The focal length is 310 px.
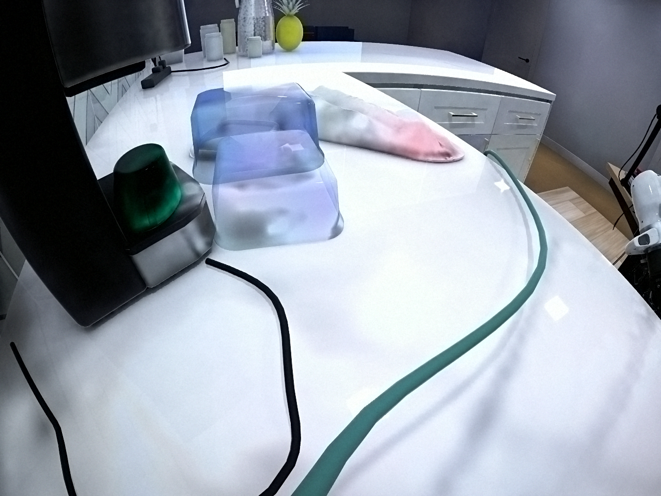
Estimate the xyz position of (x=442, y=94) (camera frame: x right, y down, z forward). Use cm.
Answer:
(41.4, -56.7, 101.4)

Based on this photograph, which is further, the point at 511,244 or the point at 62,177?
the point at 511,244

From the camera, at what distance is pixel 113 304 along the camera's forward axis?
7.92 inches

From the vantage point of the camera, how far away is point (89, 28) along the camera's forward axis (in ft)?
0.348

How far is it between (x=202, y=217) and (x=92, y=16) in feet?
0.577

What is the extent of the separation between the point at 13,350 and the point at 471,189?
52.0 cm

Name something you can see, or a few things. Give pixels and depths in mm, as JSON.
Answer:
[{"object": "translucent plastic tub", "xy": [284, 113], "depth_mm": 227}, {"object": "green container", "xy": [154, 186], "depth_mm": 203}, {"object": "pineapple", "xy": [290, 37], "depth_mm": 1101}, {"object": "jar", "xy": [214, 39], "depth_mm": 975}, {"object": "power strip", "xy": [154, 78], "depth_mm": 739}]

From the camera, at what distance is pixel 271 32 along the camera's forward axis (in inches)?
41.57

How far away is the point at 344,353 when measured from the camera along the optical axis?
202mm

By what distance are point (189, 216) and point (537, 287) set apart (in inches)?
12.34

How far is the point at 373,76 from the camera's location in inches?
34.70

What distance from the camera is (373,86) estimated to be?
927 mm

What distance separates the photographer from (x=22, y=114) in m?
0.101

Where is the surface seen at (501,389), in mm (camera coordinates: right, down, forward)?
(119, 98, 180)

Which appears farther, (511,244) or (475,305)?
(511,244)

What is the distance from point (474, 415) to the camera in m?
0.167

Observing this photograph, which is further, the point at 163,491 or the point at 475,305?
the point at 475,305

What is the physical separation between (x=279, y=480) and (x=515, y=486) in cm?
14.2
